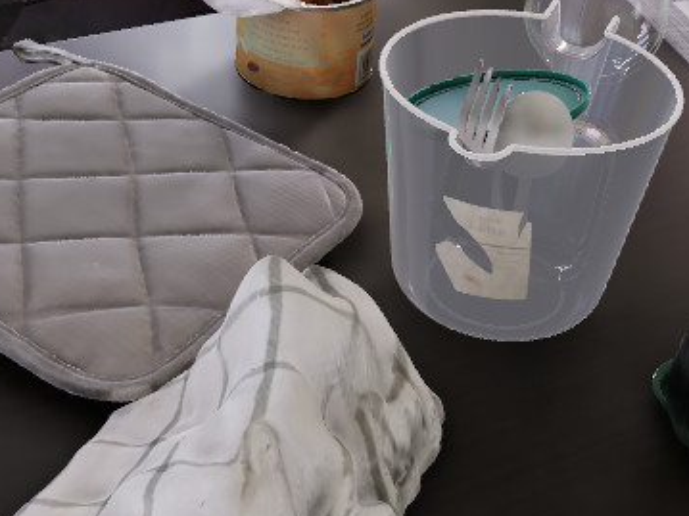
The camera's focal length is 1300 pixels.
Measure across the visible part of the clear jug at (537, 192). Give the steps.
Physical span ≈ 15.9 cm
Endpoints: (527, 11), (546, 337)
Span in the image = √((546 - 527)² + (337 - 11)²) = 327 px
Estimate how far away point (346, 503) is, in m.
0.474
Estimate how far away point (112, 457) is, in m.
0.516
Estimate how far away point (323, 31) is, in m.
0.746
